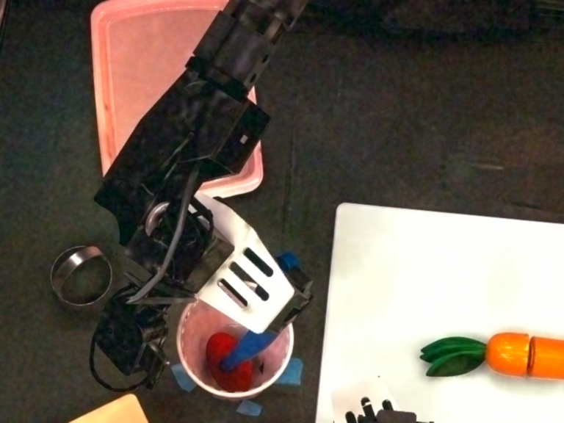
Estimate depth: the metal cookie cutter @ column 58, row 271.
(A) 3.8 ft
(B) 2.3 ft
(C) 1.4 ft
A
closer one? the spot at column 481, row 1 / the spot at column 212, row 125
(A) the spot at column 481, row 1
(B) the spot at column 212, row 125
B
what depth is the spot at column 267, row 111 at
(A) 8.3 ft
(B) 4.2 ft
B
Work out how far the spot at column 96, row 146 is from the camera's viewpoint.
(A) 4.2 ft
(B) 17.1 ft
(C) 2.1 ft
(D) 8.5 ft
A
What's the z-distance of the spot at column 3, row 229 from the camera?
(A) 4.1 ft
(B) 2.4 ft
A
